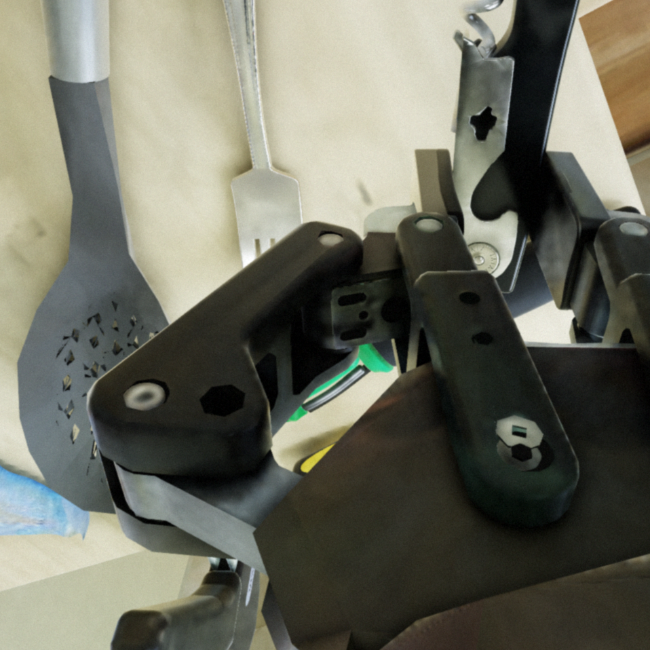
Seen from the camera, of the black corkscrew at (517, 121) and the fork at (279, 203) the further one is the fork.
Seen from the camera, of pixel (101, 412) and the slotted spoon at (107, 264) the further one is the slotted spoon at (107, 264).
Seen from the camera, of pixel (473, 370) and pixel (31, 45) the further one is pixel (31, 45).
